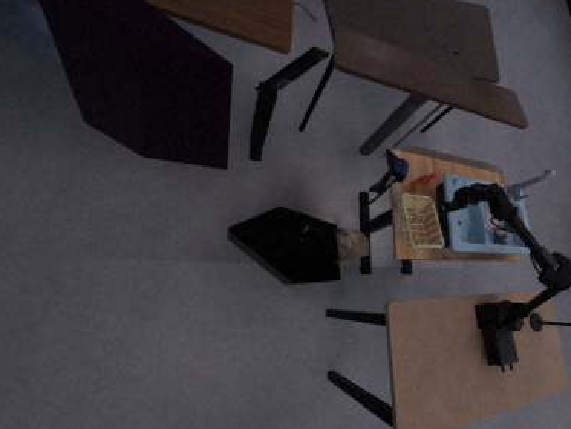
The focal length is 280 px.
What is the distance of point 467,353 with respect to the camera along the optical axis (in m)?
0.825

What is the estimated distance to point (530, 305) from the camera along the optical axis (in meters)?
0.676

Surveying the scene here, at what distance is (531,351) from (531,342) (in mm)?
33

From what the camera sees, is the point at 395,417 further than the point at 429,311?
No

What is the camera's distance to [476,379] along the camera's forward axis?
2.650ft

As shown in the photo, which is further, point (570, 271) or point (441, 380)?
point (441, 380)

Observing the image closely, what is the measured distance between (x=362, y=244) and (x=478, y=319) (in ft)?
2.037

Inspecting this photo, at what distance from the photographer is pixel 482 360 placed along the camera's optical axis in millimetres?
828

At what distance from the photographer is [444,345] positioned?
0.819 metres

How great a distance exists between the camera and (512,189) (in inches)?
34.05

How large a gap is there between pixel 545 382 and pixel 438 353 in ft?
1.686

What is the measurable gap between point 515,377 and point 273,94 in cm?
140.9

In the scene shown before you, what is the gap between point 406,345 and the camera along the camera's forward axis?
0.799 metres

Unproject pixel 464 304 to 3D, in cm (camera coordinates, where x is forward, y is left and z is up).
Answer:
(86.9, -62.1, -31.3)

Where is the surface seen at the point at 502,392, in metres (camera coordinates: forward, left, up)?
(0.810, -0.729, -0.608)

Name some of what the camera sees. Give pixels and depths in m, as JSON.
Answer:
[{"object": "blue clamp", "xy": [401, 166], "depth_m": 0.845}, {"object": "dish rack", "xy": [424, 201], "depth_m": 0.857}]

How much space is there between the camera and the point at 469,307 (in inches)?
34.23

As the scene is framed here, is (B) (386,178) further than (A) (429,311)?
Yes
